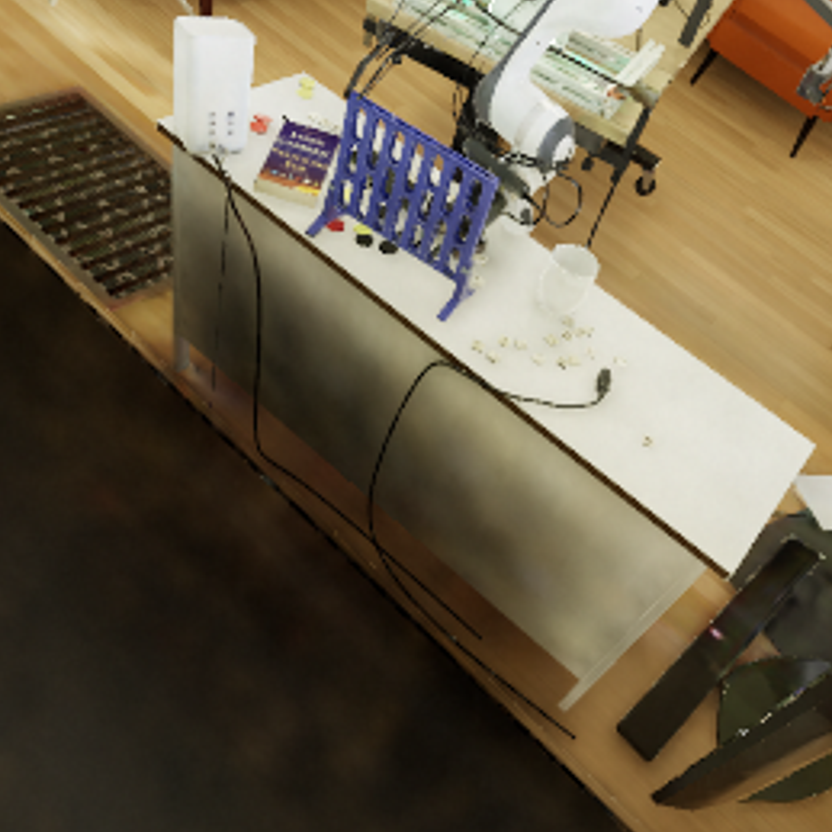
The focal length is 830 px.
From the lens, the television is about 1.27 meters away.
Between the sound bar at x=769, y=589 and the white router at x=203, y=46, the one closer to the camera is the white router.
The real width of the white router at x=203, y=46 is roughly 0.12 meters.
